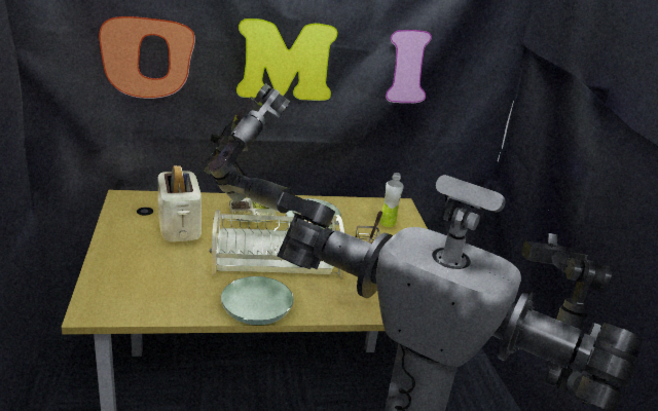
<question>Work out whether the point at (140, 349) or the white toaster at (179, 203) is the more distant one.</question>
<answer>The point at (140, 349)</answer>
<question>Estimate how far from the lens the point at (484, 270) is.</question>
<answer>1.44 meters</answer>
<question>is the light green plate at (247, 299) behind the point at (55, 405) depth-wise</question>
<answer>No</answer>
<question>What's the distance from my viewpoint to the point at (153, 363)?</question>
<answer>2.63 meters</answer>
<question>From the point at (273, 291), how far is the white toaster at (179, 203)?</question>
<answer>0.43 meters</answer>
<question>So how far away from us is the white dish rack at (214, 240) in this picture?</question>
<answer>1.93 meters</answer>
